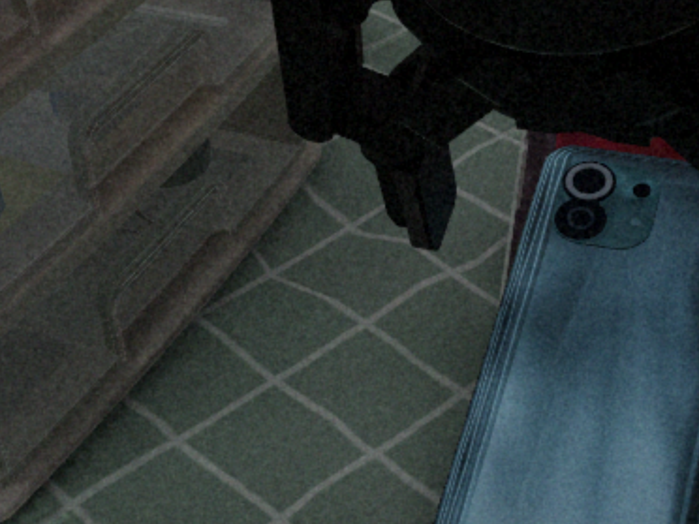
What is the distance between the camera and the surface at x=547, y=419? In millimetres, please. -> 403 millimetres.
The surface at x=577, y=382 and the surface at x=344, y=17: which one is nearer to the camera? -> Looks like the surface at x=344, y=17.
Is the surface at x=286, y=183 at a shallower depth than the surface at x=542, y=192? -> no
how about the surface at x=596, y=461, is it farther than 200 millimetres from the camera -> yes
